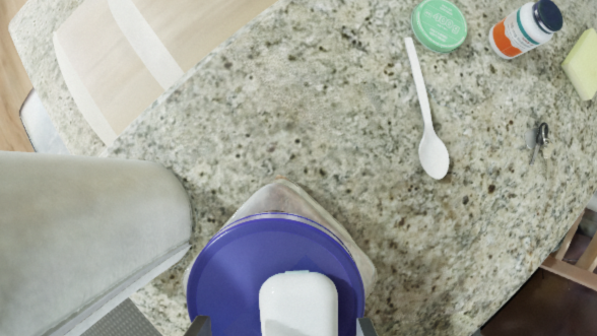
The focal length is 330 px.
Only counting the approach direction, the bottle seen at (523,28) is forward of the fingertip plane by fourteen centimetres.
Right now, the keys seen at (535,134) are forty-one centimetres from the gripper tips.
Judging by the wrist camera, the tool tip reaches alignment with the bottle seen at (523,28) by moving up.
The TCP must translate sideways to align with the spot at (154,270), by twelve centimetres to the left.
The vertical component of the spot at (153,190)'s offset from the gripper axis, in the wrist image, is six centimetres up.
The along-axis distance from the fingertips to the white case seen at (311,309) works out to two centimetres.
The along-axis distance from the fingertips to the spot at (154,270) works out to eleven centimetres.
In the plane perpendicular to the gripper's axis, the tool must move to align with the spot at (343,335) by three centimetres to the right and three centimetres down.
